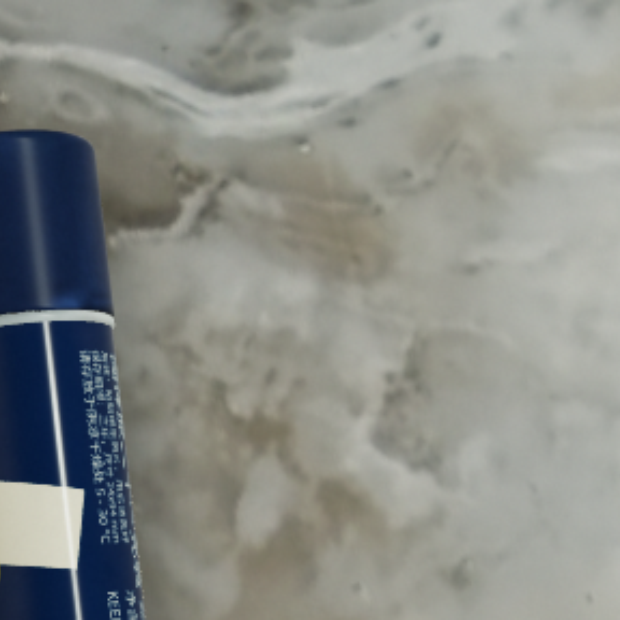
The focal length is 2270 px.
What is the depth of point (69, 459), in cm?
30.0
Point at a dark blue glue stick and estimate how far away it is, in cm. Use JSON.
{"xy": [26, 558], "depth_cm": 29.7}
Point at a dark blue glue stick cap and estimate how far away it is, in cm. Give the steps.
Position in the image: (26, 242)
Edges: (0, 131), (19, 312)
Span in pixels = sqrt((19 - 0)^2 + (312 - 131)^2) = 182 px
Physical span: about 2.5 cm
Depth = focal length * physical span / span in pixels = 2270 * 2.5 / 182 = 31.2 cm
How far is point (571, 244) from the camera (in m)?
0.340
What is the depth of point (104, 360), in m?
0.308
